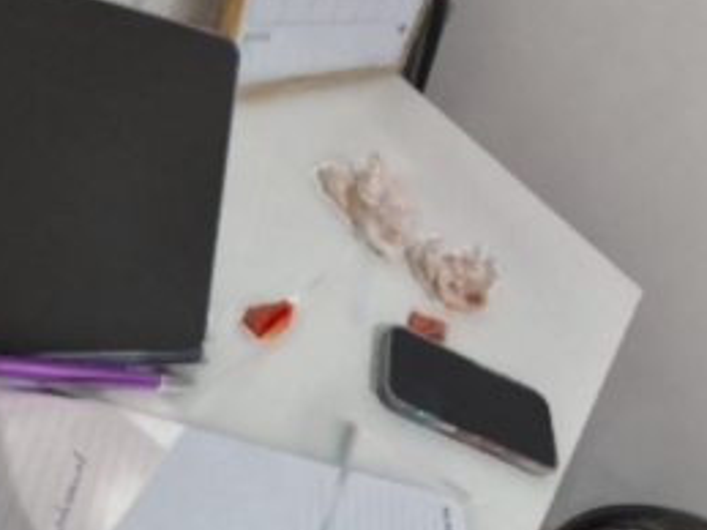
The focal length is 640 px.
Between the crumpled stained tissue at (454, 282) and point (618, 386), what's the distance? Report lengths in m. It comes to 0.640 metres.
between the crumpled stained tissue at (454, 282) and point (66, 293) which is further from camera Farther: the crumpled stained tissue at (454, 282)
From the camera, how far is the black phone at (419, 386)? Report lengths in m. Estimated at 0.442 metres.
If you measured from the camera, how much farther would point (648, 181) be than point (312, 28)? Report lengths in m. Roughly 0.282 metres.
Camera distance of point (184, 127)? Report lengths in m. Point (184, 127) sits about 0.334 metres away.
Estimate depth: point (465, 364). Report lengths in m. The camera is 0.486 metres from point (465, 364).
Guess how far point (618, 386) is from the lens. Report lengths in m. Maybe 1.048 metres.
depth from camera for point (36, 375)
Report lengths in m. About 0.296 metres.
